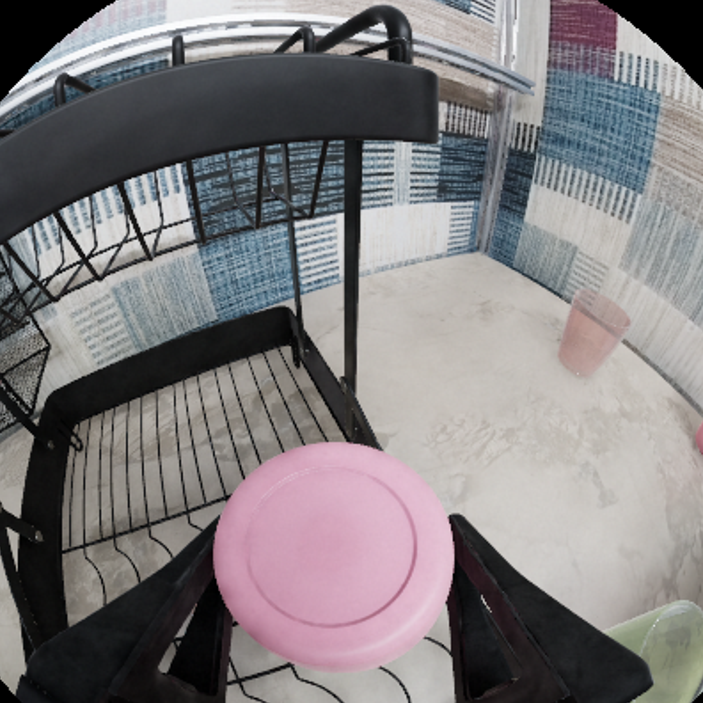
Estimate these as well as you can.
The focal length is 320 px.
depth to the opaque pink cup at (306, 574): 2.2 inches.
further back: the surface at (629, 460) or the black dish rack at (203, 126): The surface at (629, 460).
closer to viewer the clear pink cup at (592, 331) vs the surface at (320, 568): The surface at (320, 568).
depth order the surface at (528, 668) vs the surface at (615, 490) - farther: The surface at (615, 490).
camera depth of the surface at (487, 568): 2.3 inches.
